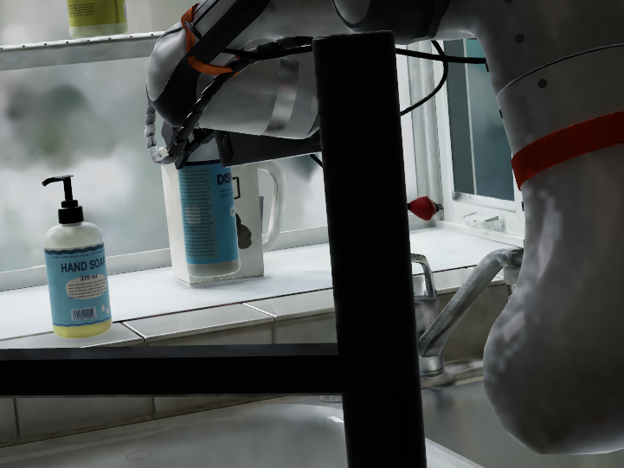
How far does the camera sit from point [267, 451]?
1.71 metres
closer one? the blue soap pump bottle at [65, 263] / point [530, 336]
point [530, 336]
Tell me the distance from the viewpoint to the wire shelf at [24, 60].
1.81 metres
